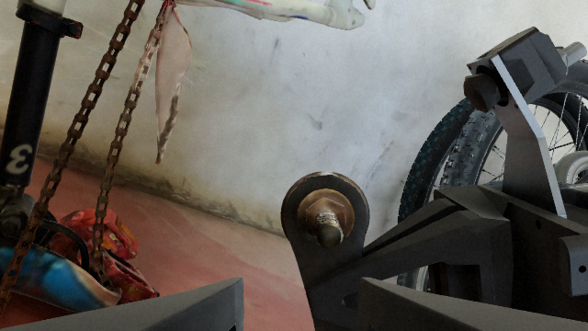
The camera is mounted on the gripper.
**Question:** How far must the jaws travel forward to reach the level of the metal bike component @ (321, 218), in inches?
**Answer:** 2.0 inches

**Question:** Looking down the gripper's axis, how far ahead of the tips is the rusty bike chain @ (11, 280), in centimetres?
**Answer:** 21.1 centimetres

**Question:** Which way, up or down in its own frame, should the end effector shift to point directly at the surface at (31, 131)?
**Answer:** Up

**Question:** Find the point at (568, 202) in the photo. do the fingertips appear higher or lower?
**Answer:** Lower

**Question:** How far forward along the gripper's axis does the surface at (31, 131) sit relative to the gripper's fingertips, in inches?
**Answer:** 9.5 inches

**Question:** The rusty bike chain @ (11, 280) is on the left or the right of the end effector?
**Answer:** Left

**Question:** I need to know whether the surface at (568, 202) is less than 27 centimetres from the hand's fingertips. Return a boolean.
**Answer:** True

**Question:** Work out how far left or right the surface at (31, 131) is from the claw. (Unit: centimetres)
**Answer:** Left 22.2 centimetres

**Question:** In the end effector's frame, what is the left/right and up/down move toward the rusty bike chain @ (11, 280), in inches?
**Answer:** Left 9.2 inches, down 4.0 inches

